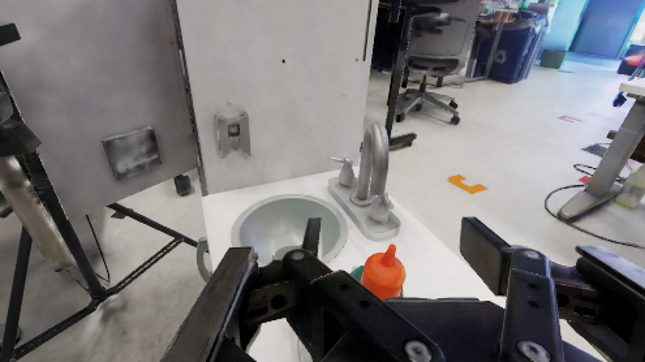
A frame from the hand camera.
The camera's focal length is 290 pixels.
Compute the distance along the gripper's forward axis from the finger tips to the faucet handle @ (378, 214). (in m) Reply in plain English. The faucet handle @ (378, 214) lies ahead of the gripper tips, along the gripper axis, by 0.236 meters.
Along the approach axis only, how far from the fingertips to the spot at pixel (365, 212)? (in m) Reply in plain English. Along the gripper's pointing direction, the spot at pixel (365, 212) lies ahead of the fingertips by 0.265 meters.
how far forward must the claw go to be level with the tap spout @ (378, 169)
(in m) Reply in plain English. Along the gripper's pointing direction, the tap spout lies ahead of the fingertips by 0.180 meters.
Seen from my wrist camera, is the spot at pixel (325, 238) above or below my line, and how far? (in m) Reply in plain English. Looking through the wrist camera, the vertical separation between the gripper's forward line and the spot at pixel (325, 238) is 0.150 meters down.
Is the spot at pixel (325, 238) left or right of the robot hand? Reply in plain English. In the photo, the spot at pixel (325, 238) is found to the left of the gripper.
